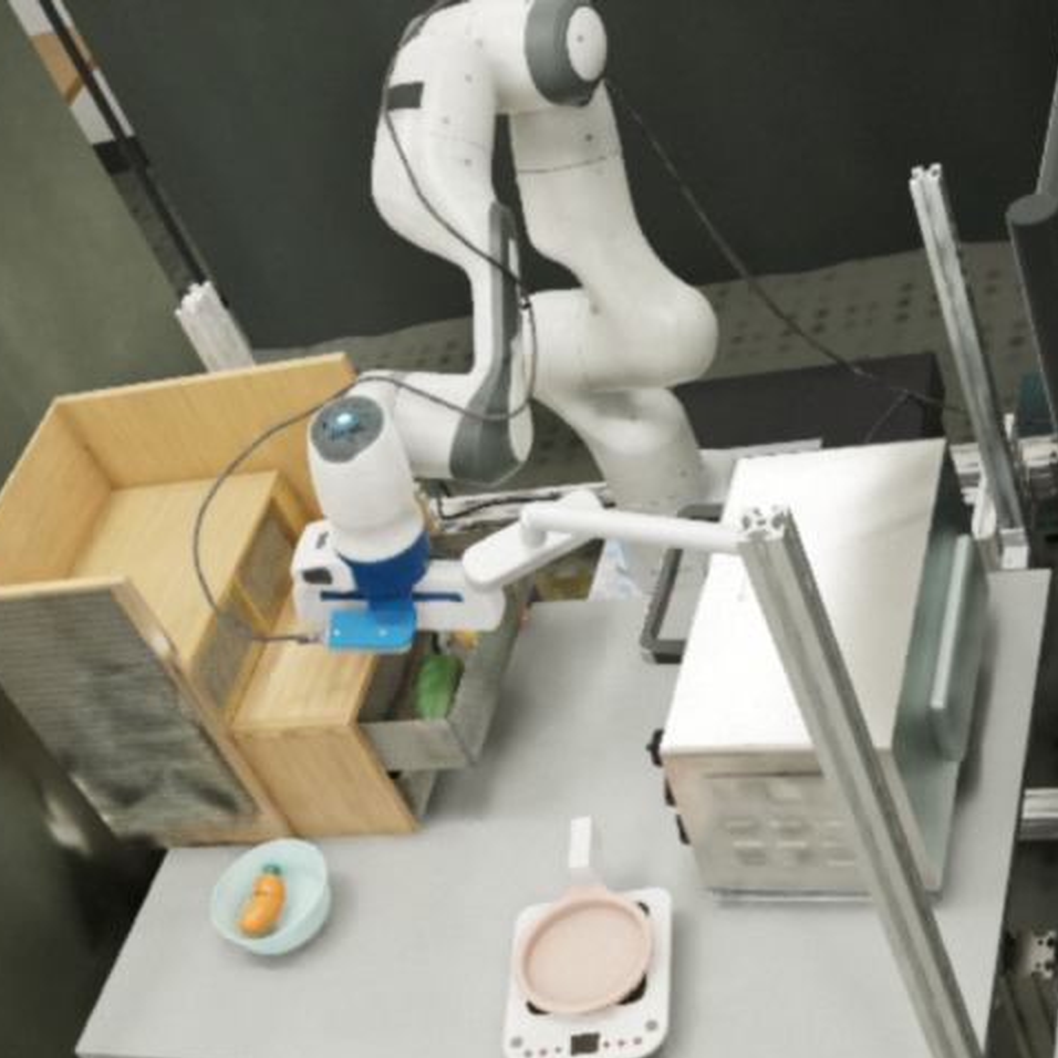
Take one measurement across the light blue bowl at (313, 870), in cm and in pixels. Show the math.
True size ≈ 12.5 cm
Edge pixels: (231, 940), (319, 852)
Size in pixels = √((319 − 231)² + (940 − 852)²) = 124 px
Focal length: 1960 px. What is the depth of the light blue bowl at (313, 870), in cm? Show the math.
Distance from the camera = focal length × true size / size in pixels = 1960 × 12.5 / 124 = 197.6 cm
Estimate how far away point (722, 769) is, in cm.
166.7
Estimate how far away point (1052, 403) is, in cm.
71.4
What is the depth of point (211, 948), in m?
2.027
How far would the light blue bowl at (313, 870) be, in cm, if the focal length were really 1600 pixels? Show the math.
Distance from the camera = focal length × true size / size in pixels = 1600 × 12.5 / 124 = 161.3 cm
